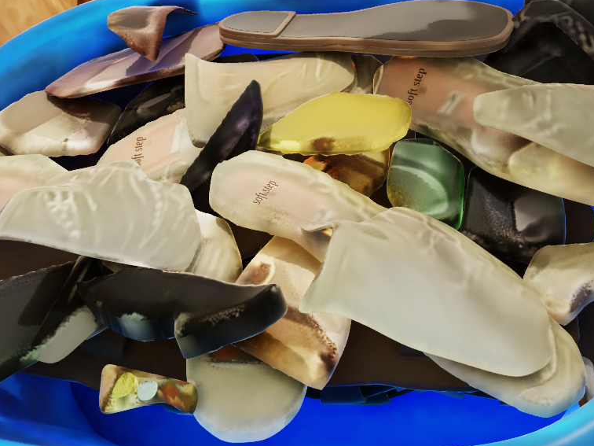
Question: How do the upturned sandal at 474,28 and the spot at 43,261 compare, which is closer to the camera?
Answer: upturned sandal at 474,28

Question: How far off is the black shoe at 117,301 from whoever took this picture? I need it in centimeters. Leave out the unit.
Answer: 41.1

Question: How do the spot at 559,46 and the spot at 585,278 compare, which is closer to the camera?
Answer: spot at 585,278

Question: between the spot at 524,113 and the spot at 62,236 which is further from camera
Answer: spot at 62,236

